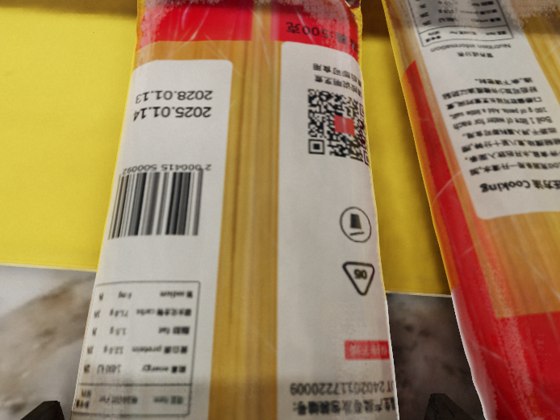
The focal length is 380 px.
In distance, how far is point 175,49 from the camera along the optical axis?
12.0 centimetres

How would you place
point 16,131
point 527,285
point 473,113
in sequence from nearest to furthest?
point 527,285, point 473,113, point 16,131

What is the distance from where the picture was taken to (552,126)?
11.1 cm

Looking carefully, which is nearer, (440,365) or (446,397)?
(446,397)

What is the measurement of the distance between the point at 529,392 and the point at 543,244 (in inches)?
1.41

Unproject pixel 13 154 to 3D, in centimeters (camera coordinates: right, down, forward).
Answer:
(-9.7, -2.0, 13.7)

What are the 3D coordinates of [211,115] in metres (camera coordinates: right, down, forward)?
(-0.020, -0.028, 0.111)

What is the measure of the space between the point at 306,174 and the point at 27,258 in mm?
95

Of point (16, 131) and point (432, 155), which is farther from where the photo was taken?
point (16, 131)

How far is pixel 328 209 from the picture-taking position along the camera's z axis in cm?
10.4

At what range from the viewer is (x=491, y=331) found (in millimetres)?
96

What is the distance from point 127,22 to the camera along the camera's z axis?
163mm

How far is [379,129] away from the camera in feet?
0.483

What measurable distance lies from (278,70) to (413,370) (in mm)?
104

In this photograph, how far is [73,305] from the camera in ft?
0.406

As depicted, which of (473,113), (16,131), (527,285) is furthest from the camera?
(16,131)

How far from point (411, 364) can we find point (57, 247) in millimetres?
121

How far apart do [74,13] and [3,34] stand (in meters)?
0.029

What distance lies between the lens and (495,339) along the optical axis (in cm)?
9.5

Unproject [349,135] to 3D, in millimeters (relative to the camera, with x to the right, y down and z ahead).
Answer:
(21, -23, 115)

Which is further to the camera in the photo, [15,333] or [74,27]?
[74,27]

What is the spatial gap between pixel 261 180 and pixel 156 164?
30 millimetres

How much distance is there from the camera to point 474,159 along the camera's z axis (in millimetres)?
109
